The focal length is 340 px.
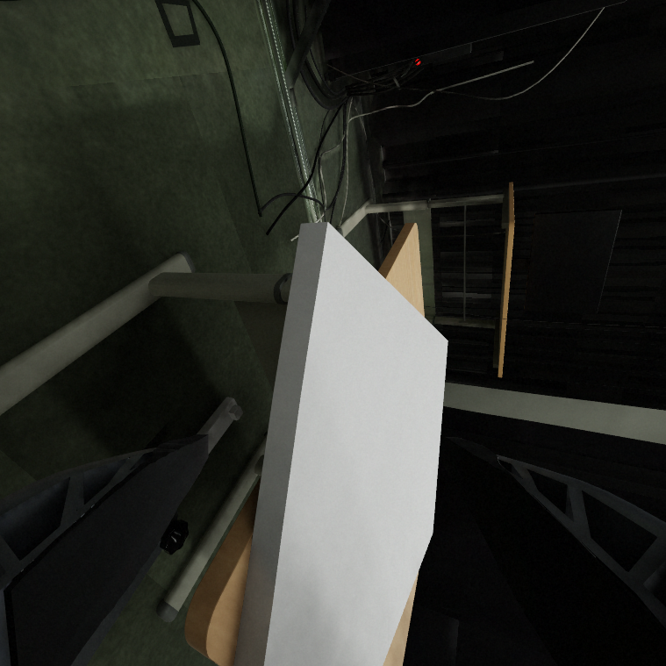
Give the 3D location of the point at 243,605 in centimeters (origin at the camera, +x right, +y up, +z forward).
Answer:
(-5.7, -17.0, 23.1)

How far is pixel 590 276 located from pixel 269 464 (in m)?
1.93

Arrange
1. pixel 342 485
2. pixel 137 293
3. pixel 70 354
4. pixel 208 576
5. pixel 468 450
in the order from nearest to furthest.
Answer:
pixel 468 450 < pixel 208 576 < pixel 342 485 < pixel 70 354 < pixel 137 293

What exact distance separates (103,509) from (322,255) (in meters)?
0.20

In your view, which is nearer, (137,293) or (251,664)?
(251,664)

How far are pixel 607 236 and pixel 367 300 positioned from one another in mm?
1717

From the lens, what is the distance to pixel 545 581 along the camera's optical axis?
7.0 centimetres

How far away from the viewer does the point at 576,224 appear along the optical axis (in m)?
1.51

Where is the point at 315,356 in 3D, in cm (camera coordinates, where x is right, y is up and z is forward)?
(-1.3, -1.5, 24.3)

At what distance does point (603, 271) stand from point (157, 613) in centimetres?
208.3

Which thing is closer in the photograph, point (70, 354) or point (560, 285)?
point (70, 354)

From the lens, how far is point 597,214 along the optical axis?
145.9 centimetres

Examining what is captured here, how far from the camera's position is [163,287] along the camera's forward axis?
2.287 feet

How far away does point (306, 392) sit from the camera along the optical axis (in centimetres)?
23.6

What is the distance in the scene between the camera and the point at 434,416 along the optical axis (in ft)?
2.69

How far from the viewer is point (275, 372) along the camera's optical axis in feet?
2.66

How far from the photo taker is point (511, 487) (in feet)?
0.27
